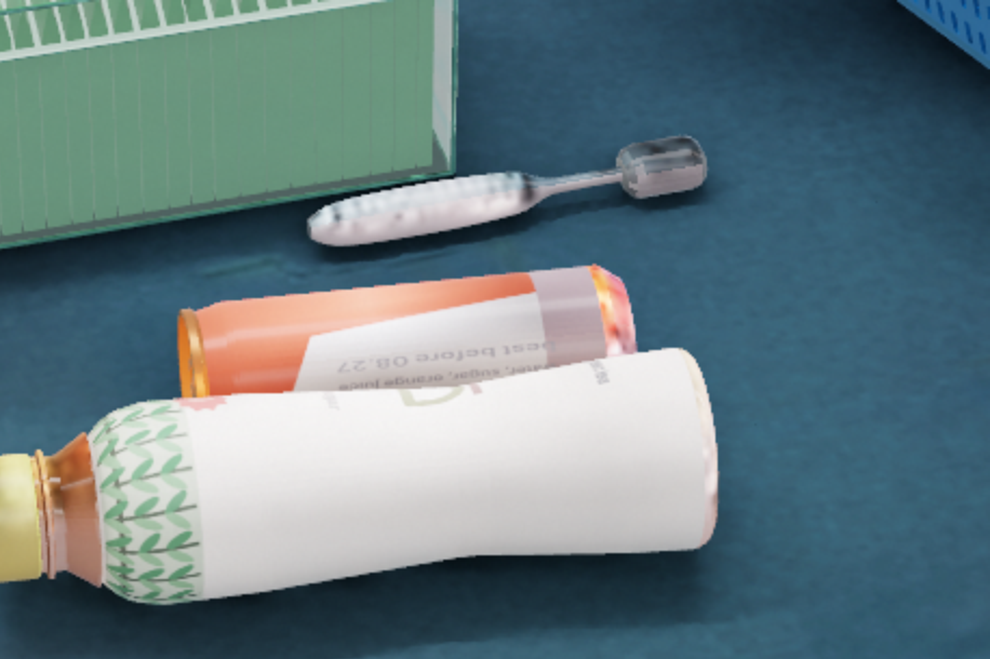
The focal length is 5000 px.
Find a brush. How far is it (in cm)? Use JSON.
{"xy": [636, 167], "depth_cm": 170.7}
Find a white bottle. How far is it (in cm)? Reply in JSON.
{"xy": [372, 510], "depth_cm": 152.4}
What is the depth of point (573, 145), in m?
1.74
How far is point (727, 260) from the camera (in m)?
1.69
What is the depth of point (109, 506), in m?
1.52
